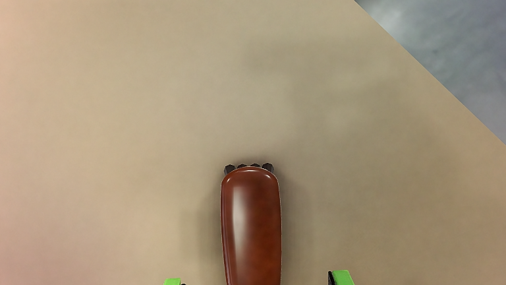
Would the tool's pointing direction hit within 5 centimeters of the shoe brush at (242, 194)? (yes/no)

yes

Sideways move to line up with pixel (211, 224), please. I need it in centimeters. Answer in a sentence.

The horizontal offset in the image from the tool tip to pixel (211, 224) is 2.7 centimeters to the left.

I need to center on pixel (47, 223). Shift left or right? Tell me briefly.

Relative to my fingers, pixel (47, 223) is on my left.

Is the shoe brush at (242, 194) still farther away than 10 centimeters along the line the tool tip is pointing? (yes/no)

no

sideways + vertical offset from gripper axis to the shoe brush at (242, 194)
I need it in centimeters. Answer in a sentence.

Move the gripper 0.7 centimeters to the left and 2.6 centimeters up.

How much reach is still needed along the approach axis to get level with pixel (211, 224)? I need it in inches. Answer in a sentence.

The forward distance from the fingertips along the gripper's axis to pixel (211, 224) is 2.6 inches.

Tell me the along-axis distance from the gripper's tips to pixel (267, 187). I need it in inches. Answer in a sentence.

The gripper's remaining advance to be level with pixel (267, 187) is 1.8 inches.

